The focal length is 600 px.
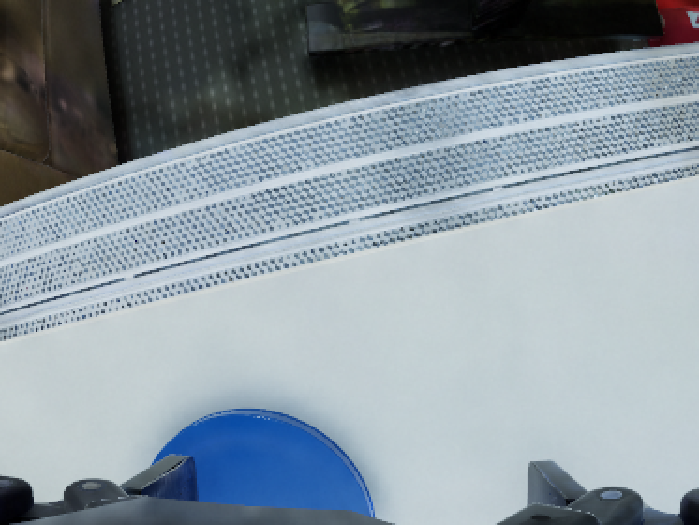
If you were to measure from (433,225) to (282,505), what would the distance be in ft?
0.713

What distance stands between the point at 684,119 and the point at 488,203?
0.494ft

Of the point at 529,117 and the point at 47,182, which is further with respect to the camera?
the point at 47,182

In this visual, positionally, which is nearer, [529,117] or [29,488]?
[29,488]

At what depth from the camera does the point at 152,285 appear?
367mm

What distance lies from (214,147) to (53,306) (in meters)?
0.154

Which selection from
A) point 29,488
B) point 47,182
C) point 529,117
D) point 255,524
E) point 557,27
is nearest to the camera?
point 255,524

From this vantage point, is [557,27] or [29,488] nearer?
[29,488]

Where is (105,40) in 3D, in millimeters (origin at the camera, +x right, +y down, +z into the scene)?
(-474, -427, 1036)

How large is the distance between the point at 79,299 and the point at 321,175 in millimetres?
180

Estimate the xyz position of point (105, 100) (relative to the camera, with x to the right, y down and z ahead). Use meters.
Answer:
(-0.399, -0.264, 0.898)

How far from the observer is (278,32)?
39.63 inches

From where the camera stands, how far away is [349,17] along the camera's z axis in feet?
3.030

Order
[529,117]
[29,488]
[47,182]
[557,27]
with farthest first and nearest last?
[557,27] → [47,182] → [529,117] → [29,488]

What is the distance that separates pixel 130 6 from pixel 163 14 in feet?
0.263

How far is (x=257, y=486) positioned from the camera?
176mm

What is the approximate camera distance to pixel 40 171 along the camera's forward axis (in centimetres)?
66.2

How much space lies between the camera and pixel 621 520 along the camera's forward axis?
0.085m

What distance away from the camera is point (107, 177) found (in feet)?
1.223

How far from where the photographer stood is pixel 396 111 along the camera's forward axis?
1.190ft

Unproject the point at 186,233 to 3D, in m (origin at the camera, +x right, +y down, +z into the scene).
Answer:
(-0.103, -0.018, 0.366)

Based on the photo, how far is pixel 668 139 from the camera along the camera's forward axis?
34.6 cm

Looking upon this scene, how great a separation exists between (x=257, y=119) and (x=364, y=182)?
2.252ft
